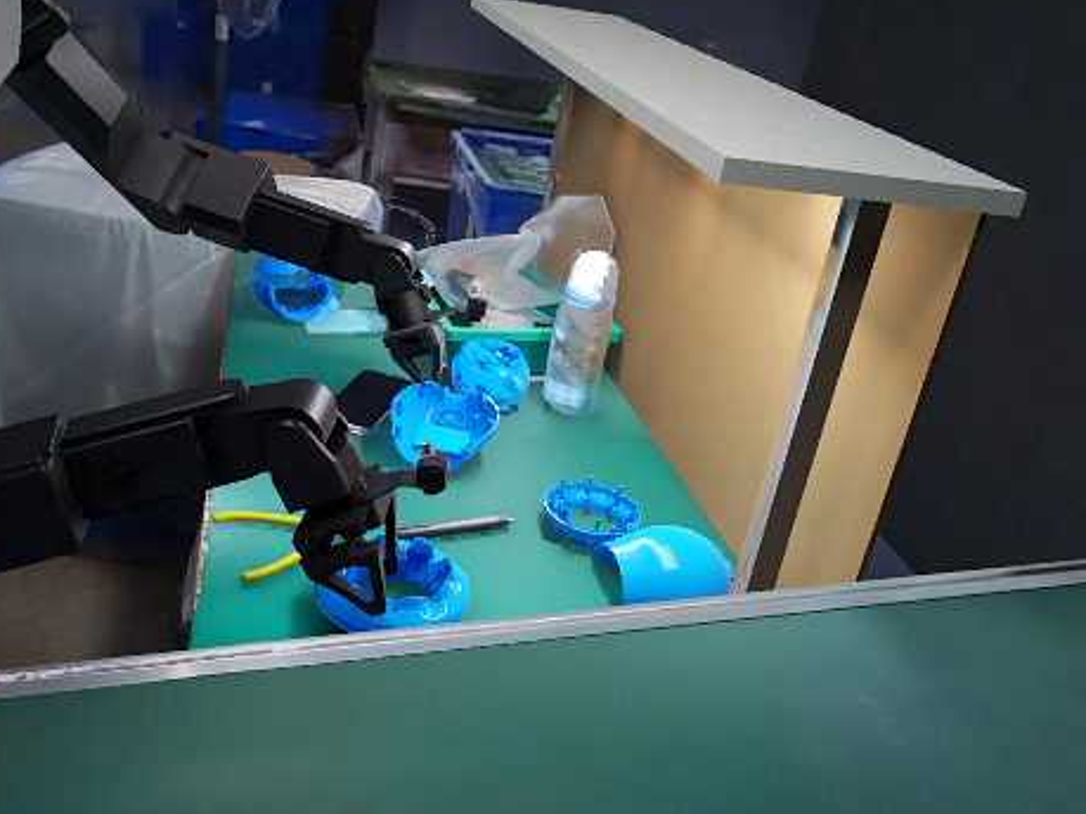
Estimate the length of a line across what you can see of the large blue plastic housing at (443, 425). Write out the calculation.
True size ≈ 13.0 cm
Endpoints: (392, 419), (494, 432)
Size in pixels = √((494 − 392)² + (432 − 419)²) = 103 px
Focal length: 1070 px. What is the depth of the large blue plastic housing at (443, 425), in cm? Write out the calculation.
Distance from the camera = focal length × true size ÷ size in pixels = 1070 × 13.0 ÷ 103 = 135.0 cm
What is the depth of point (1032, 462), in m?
2.35
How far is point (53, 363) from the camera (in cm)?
205.9
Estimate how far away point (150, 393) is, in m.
2.06
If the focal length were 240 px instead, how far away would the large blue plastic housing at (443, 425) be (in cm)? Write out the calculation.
Distance from the camera = focal length × true size ÷ size in pixels = 240 × 13.0 ÷ 103 = 30.3 cm
